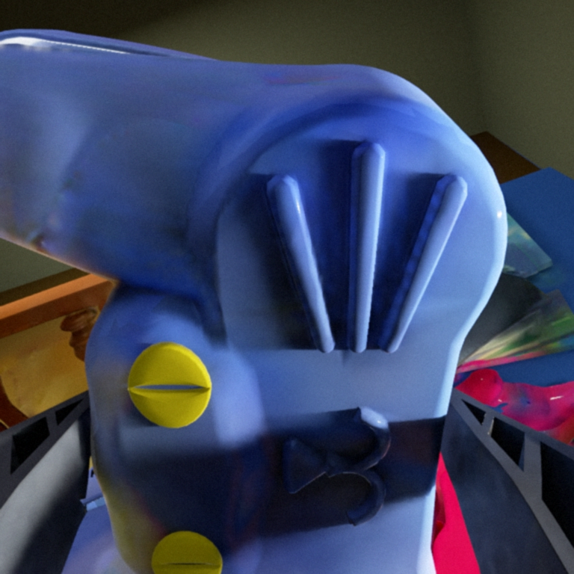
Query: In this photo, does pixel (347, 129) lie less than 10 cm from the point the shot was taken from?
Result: Yes.
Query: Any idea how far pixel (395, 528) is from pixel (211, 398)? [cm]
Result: The Euclidean distance from pixel (395, 528) to pixel (211, 398) measures 4.2 cm.
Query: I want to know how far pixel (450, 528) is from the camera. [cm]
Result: Along the camera's viewing axis, pixel (450, 528) is 37.4 cm out.
